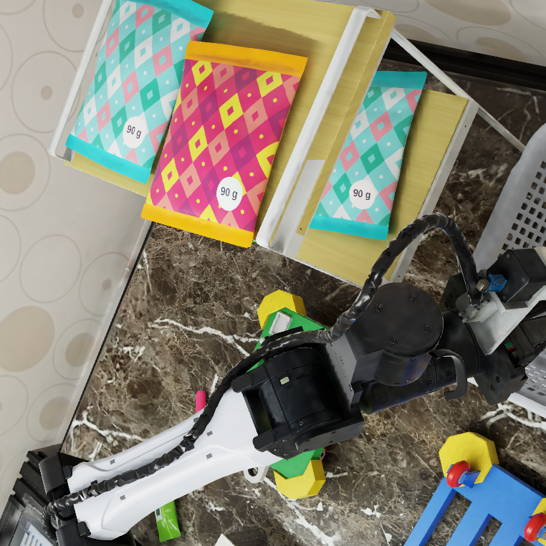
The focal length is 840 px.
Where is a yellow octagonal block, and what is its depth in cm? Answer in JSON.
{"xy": [288, 487], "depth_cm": 94.3}
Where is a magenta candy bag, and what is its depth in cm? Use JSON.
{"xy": [247, 94], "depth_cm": 67.6}
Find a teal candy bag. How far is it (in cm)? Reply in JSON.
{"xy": [143, 54], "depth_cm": 74.9}
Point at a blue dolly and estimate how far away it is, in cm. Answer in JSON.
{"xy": [461, 465], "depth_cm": 82.3}
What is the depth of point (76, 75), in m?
0.817
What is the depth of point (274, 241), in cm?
66.3
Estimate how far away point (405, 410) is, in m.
0.933
